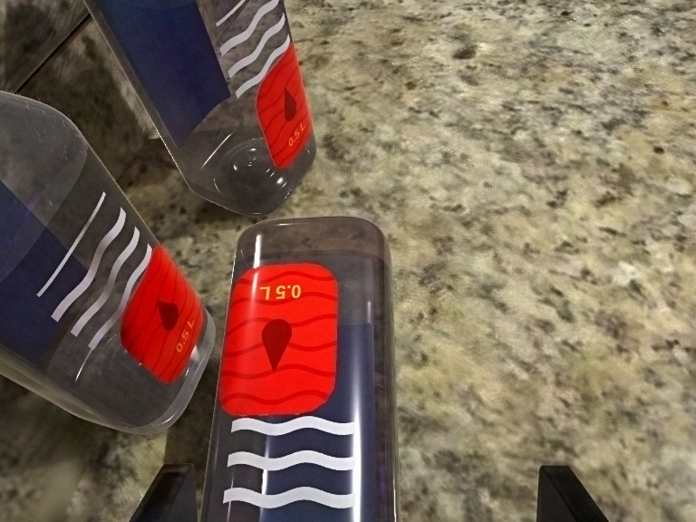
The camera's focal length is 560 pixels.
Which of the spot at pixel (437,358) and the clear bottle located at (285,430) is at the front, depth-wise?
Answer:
The clear bottle located at (285,430) sits closer.
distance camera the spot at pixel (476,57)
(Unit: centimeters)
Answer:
That's 33.0 centimeters.
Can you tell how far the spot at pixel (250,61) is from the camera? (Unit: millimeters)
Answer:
214 millimeters, roughly.
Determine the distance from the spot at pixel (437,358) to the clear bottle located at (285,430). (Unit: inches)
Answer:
3.6 inches or so.
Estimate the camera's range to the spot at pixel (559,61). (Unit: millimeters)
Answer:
Roughly 321 millimeters.
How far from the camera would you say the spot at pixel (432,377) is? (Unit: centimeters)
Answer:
Estimated at 23.4 centimeters.
